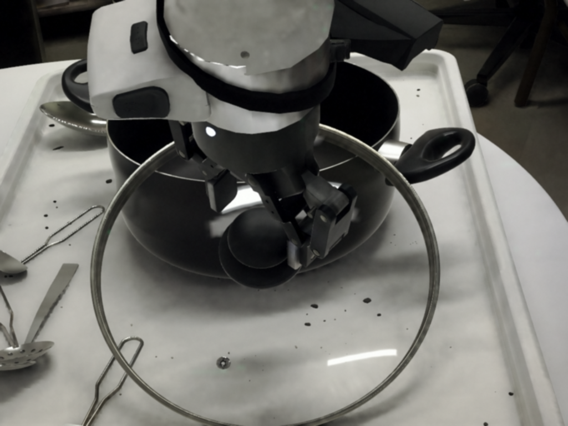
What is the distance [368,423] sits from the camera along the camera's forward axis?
2.412ft

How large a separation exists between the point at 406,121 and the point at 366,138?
0.399 ft

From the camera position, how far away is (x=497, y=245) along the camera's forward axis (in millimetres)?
872

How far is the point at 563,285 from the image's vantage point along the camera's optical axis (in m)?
0.864

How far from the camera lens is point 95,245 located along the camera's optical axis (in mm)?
791

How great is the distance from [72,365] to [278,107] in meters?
0.332

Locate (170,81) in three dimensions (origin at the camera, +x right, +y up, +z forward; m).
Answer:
(-0.057, 0.066, 0.560)

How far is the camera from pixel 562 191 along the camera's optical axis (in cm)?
233.8

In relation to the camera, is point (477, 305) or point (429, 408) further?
point (477, 305)

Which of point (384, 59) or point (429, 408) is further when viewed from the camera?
point (429, 408)

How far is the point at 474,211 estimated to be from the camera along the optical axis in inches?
36.80

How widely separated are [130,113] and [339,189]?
13.8cm

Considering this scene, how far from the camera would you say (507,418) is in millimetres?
731

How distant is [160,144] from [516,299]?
14.69 inches

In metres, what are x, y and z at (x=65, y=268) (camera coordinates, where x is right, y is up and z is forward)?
(-0.180, -0.046, 0.917)

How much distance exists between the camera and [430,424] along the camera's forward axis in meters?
0.730

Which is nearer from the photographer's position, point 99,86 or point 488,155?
point 99,86
